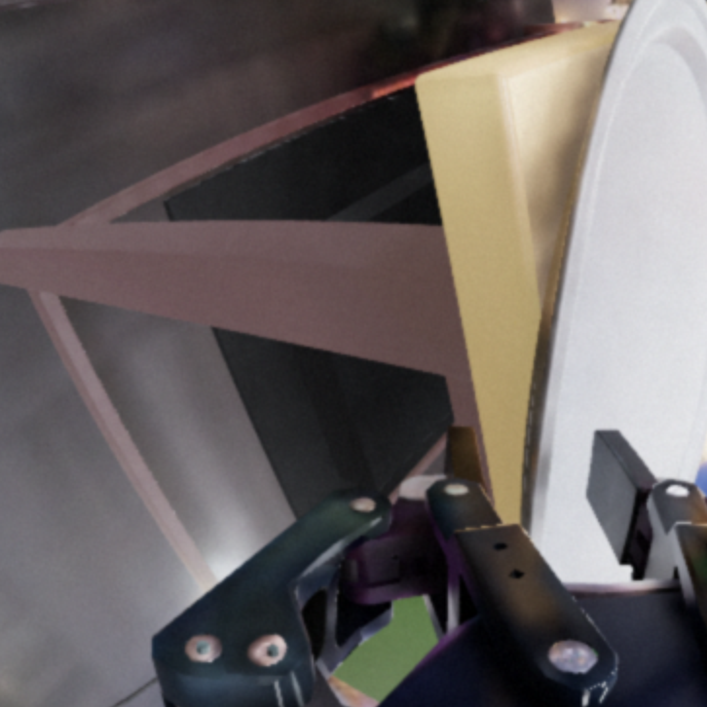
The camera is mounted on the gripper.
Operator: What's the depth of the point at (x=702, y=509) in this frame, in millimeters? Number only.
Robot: 109
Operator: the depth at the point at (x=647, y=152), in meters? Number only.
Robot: 0.218
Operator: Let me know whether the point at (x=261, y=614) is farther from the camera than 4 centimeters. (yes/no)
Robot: Yes.
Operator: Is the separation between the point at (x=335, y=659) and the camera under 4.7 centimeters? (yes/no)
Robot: No.
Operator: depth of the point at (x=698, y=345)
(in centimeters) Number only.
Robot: 35.3
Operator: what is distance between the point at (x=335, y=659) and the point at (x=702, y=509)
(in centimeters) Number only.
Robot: 7.8
